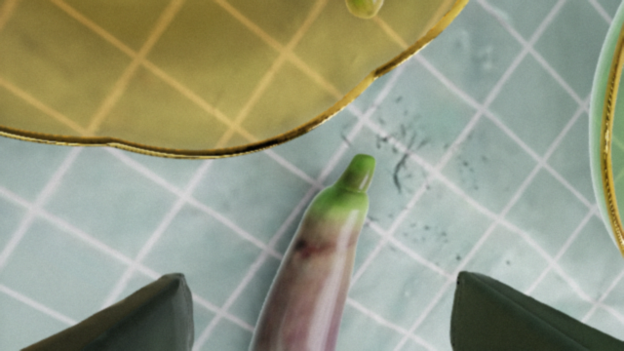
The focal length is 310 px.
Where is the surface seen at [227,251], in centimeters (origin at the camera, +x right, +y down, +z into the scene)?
(-4.1, 3.7, 15.1)

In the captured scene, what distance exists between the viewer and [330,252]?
0.12 metres

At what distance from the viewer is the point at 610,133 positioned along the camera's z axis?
0.13 meters

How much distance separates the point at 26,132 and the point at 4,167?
0.185ft

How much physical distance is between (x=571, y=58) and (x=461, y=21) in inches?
2.57

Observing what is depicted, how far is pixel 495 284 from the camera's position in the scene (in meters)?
0.07

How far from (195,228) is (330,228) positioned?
0.219 feet

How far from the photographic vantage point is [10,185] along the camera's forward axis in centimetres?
13.2

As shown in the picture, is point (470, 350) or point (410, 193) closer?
point (470, 350)

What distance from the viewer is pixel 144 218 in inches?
5.61

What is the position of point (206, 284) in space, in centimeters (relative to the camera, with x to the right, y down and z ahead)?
(-5.2, 5.3, 15.2)

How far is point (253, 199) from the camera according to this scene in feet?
0.49

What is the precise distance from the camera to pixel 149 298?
0.06 m

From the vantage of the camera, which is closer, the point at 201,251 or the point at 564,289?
the point at 201,251

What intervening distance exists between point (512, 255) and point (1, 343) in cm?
26.0

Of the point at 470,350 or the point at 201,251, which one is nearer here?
the point at 470,350

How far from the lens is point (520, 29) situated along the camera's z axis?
155 millimetres

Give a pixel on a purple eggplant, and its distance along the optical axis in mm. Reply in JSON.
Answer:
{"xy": [322, 244], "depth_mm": 123}
